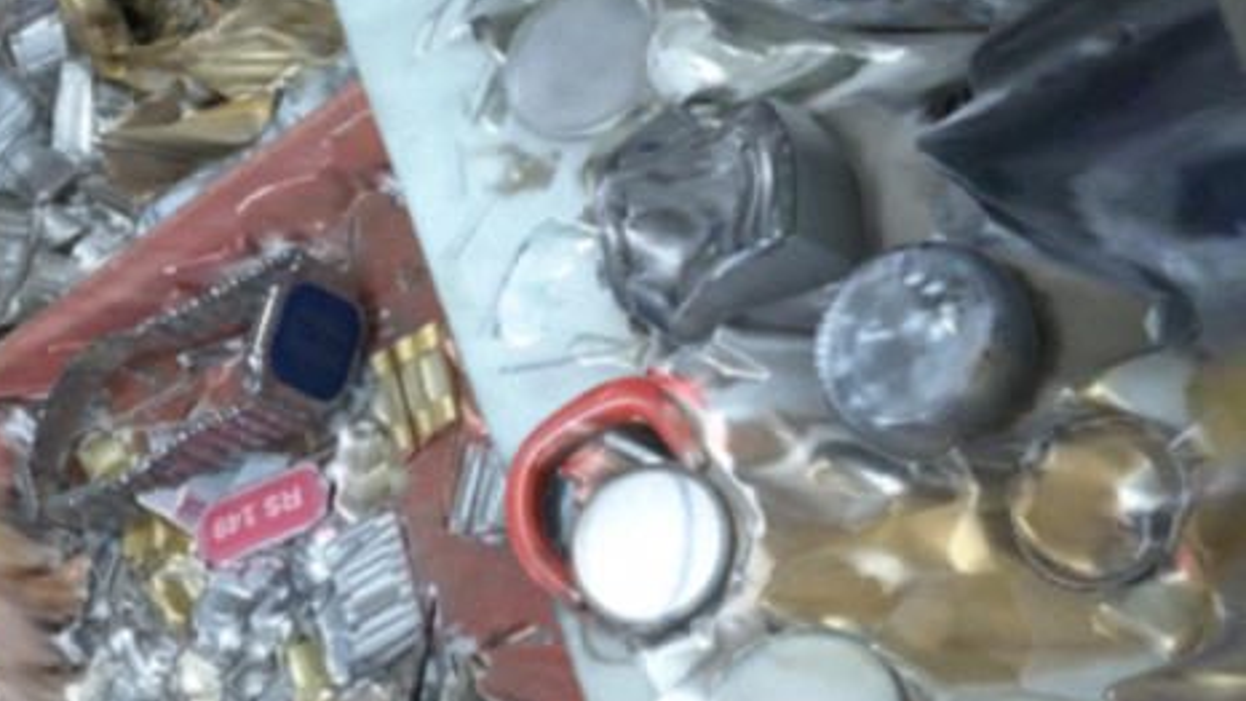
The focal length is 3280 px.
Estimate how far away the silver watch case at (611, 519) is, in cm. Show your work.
Real size ≈ 4.3 cm
Edge pixels: (522, 564), (702, 474)
Size in pixels = √((702 − 522)² + (564 − 474)²) = 201 px
Distance from the camera = focal length × real size / size in pixels = 3280 × 4.3 / 201 = 70.2 cm
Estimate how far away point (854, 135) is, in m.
0.681
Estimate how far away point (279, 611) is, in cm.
81.8
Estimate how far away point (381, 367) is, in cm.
81.9
